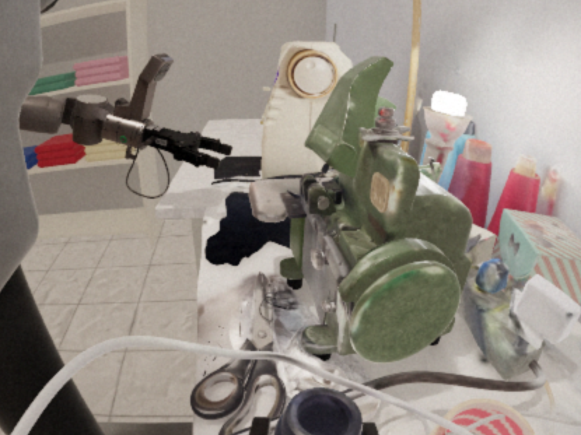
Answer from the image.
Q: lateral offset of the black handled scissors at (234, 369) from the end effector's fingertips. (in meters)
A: Roughly 0.068m to the left for the black handled scissors at (234, 369).
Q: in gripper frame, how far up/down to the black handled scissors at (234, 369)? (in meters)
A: The up/down offset of the black handled scissors at (234, 369) from the tool axis, in the tool frame, is 0.052m down.
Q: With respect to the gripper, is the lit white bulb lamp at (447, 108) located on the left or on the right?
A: From what I can see, right.
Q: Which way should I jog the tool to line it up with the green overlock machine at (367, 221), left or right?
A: Easy: right.
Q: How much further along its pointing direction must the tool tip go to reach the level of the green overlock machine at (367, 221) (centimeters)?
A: 15.7cm.
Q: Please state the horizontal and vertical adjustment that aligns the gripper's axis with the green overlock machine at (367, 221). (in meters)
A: The in-plane displacement from the gripper axis to the green overlock machine at (367, 221) amounts to 0.048m to the right and 0.087m up.
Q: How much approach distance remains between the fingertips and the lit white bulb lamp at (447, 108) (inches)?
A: About 12.5in.
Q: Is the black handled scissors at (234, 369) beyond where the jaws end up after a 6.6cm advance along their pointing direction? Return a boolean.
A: true
